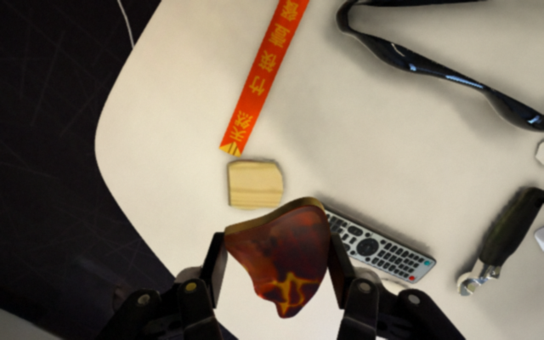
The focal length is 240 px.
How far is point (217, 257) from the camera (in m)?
0.125
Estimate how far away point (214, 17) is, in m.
0.233
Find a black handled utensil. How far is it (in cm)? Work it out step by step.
Pixel: (467, 282)
Edge pixels: (467, 295), (539, 188)
Span in the image = √((539 - 467)² + (295 - 188)²) = 129 px
True span ≈ 18.5 cm
Depth = focal length × true span / span in the image = 240 × 18.5 / 129 = 34.4 cm
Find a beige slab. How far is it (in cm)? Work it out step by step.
Pixel: (242, 189)
Edge pixels: (227, 185), (282, 183)
Span in the image = √((282 - 227)² + (185 - 183)²) = 55 px
True span ≈ 6.9 cm
Depth = focal length × true span / span in the image = 240 × 6.9 / 55 = 30.1 cm
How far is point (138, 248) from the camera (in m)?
1.270
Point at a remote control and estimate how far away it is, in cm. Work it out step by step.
Pixel: (369, 251)
Edge pixels: (363, 262), (379, 229)
Span in the image = √((379 - 363)² + (262 - 229)²) = 37 px
True span ≈ 5.1 cm
Depth = focal length × true span / span in the image = 240 × 5.1 / 37 = 33.1 cm
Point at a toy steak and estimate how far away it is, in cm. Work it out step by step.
Pixel: (288, 257)
Edge pixels: (249, 275), (328, 244)
Span in the image = √((328 - 249)² + (275 - 244)²) = 85 px
True span ≈ 5.5 cm
Depth = focal length × true span / span in the image = 240 × 5.5 / 85 = 15.5 cm
